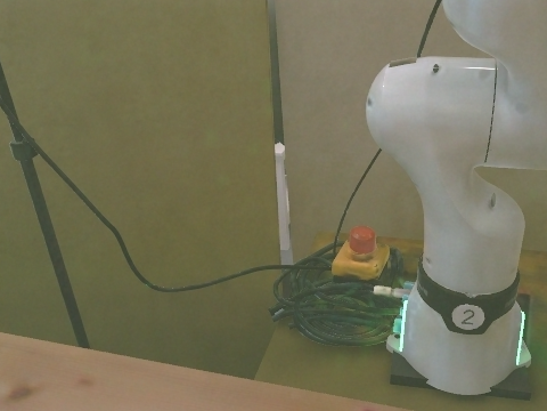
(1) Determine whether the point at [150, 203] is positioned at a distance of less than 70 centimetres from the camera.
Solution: no
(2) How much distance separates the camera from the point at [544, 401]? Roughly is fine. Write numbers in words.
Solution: sixty-one centimetres
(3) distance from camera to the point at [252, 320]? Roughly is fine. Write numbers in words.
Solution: one hundred twenty-eight centimetres
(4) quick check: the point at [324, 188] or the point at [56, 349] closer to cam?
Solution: the point at [56, 349]
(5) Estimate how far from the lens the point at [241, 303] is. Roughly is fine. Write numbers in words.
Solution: one hundred twenty-four centimetres
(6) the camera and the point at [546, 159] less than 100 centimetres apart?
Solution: yes
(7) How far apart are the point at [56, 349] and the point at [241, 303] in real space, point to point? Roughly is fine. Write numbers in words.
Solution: seventy-three centimetres
